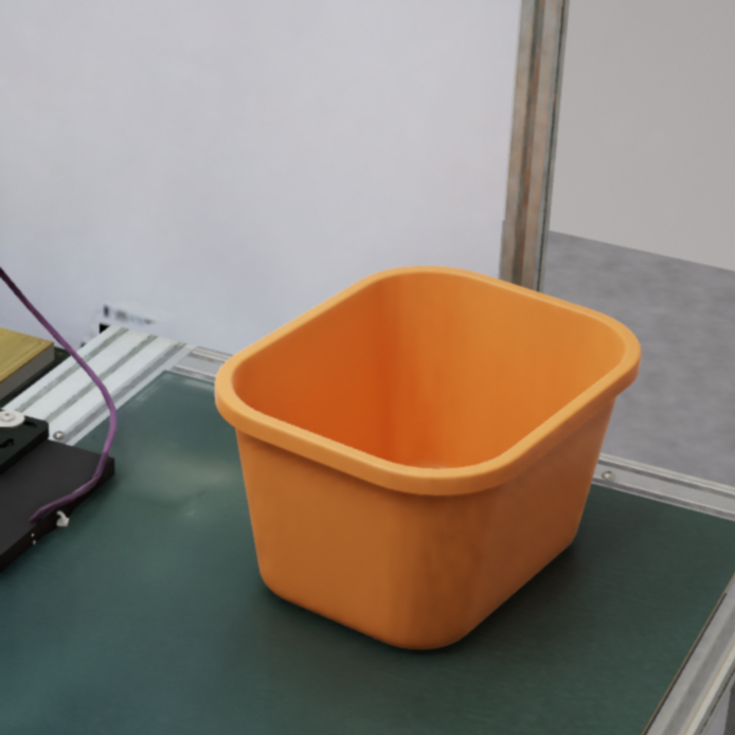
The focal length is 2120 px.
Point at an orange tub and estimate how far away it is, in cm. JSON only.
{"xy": [394, 508], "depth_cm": 143.5}
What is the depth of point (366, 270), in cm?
180.4
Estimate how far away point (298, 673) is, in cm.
148.9
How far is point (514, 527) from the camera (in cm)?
151.0
